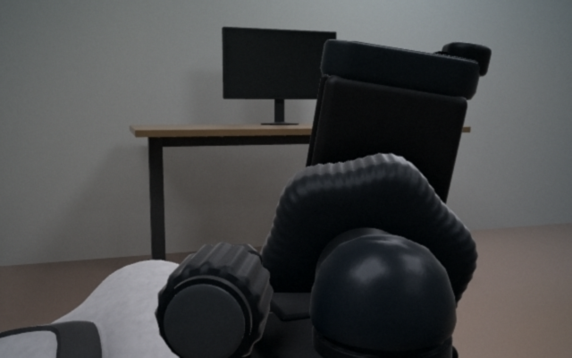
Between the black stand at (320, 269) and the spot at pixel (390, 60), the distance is 2.4in.
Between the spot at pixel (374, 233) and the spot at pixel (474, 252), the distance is 0.9in.
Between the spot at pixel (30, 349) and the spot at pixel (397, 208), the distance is 8.9in.
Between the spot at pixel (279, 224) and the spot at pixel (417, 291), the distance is 1.5in.
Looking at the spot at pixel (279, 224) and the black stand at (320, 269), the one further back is the spot at pixel (279, 224).
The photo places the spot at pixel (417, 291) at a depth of 3.1in.
